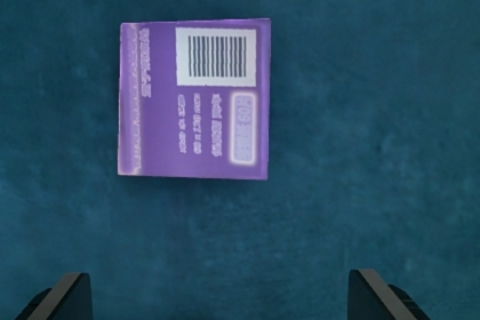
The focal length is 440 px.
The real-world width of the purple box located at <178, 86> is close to 2.5 inches.
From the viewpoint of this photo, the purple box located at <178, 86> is 7.3 inches away.
